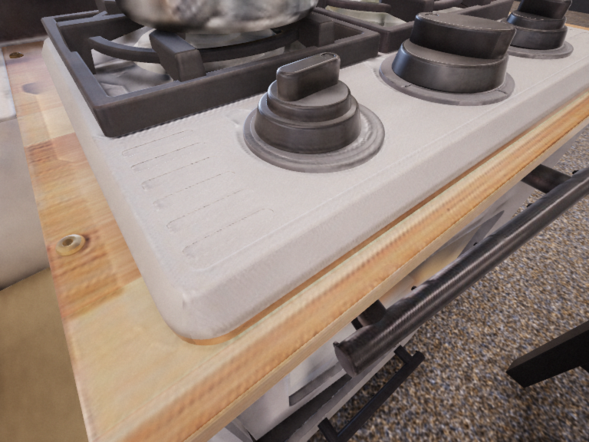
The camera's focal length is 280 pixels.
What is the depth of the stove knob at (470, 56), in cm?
11.3
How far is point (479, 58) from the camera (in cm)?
11.5
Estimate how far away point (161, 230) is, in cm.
6.9
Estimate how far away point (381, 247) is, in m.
0.081
